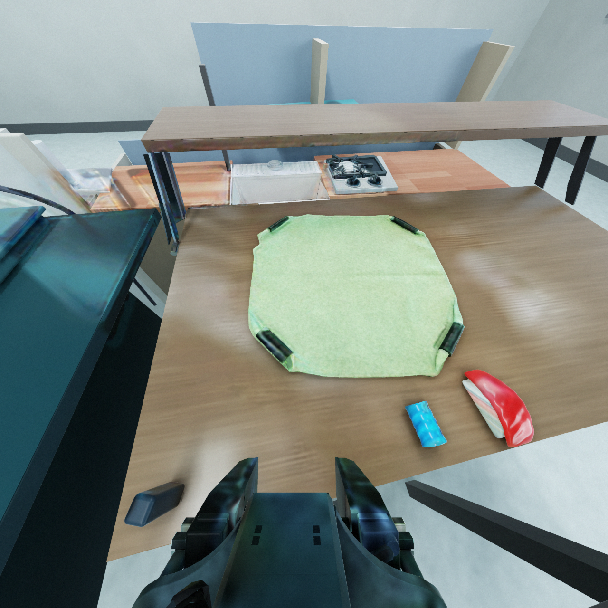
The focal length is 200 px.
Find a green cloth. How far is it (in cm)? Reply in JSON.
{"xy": [333, 270], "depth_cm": 31.7}
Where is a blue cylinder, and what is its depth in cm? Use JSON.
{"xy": [424, 421], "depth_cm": 18.9}
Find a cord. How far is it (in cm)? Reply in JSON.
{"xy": [64, 210], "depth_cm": 36.6}
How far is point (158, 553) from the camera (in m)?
0.636
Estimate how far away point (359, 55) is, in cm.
67.1
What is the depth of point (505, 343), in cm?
25.7
